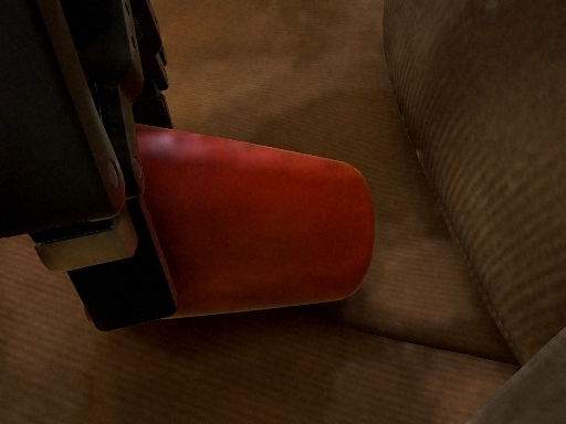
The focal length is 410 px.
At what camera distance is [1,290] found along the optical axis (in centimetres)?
16.3

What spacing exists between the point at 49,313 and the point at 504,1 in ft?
0.621

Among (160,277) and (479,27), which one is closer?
(160,277)

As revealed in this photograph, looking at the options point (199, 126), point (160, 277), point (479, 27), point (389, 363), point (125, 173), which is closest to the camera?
point (125, 173)

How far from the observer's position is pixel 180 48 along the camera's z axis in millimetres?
294

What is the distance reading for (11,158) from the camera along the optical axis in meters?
0.059

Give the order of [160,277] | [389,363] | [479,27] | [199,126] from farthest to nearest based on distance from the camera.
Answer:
1. [199,126]
2. [389,363]
3. [479,27]
4. [160,277]

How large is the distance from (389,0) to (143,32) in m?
0.113

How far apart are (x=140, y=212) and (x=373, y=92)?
19.2cm

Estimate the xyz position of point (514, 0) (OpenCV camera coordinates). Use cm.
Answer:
(6.7, -6.1, 11.7)

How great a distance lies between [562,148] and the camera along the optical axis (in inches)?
4.35

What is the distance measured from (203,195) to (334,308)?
8.6cm

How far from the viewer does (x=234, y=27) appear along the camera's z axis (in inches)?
12.18

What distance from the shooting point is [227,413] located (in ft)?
0.445

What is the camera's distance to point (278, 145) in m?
0.227

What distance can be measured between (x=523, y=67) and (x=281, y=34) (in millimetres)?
214

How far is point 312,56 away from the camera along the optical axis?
0.274 m

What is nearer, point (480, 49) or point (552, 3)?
point (552, 3)

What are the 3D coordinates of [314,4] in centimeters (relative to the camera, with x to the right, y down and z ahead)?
(2.5, -16.3, 32.0)

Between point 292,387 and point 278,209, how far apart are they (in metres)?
0.065

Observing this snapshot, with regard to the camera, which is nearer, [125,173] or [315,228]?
[125,173]

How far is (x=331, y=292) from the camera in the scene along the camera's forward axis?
0.488ft

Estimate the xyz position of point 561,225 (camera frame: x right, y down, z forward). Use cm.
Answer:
(7.9, 0.4, 11.5)
